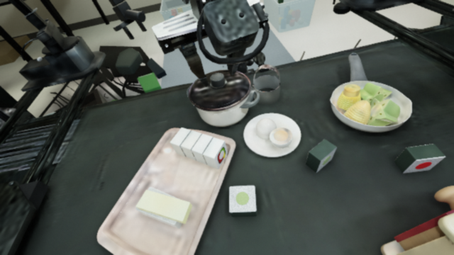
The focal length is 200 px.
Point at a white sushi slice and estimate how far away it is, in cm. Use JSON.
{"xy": [194, 137], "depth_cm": 33.9}
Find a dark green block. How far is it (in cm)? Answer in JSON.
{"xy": [318, 161], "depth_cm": 28.3}
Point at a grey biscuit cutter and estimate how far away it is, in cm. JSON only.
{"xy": [269, 100], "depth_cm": 41.1}
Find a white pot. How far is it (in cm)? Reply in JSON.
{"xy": [235, 111], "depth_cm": 36.1}
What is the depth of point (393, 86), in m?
0.398
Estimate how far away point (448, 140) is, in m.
0.307
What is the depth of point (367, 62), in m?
0.459
